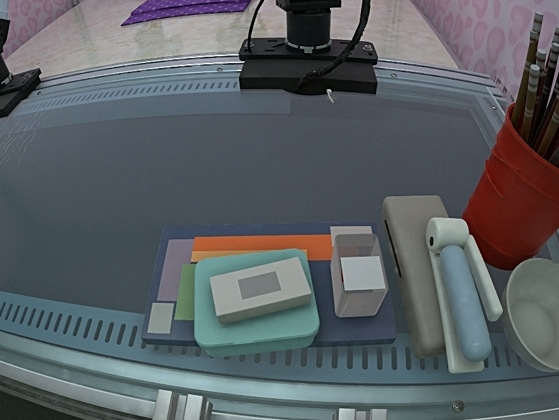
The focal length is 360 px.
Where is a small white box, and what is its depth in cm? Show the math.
Location: (231, 305)
Endpoints: (213, 301), (306, 279)
Size in the image = sqrt((306 - 213)**2 + (301 - 279)**2) = 96 px
True size ~ 5.8 cm
Depth = focal length * true size / size in the image = 360 * 5.8 / 96 = 21.8 cm
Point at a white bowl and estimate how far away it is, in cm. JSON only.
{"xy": [548, 338], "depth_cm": 22.1}
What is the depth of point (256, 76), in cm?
42.4
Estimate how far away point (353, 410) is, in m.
0.187
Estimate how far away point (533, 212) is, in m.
0.204
